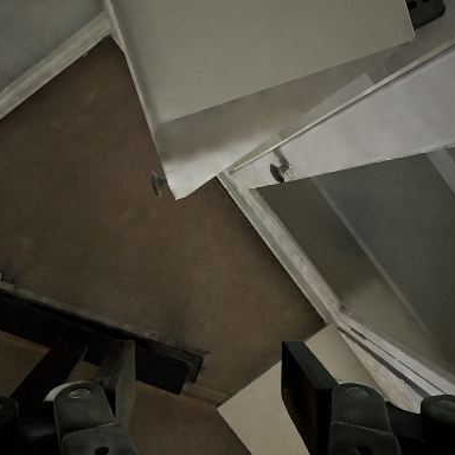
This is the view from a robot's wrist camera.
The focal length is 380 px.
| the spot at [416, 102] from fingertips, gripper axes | Right by 133 mm, up by 120 mm, forward by 100 mm. |
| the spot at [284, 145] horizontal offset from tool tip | Right by 119 mm. |
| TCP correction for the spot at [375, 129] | Right by 136 mm, up by 114 mm. |
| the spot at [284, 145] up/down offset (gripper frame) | Up by 131 mm. |
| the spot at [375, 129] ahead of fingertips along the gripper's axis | 157 mm. |
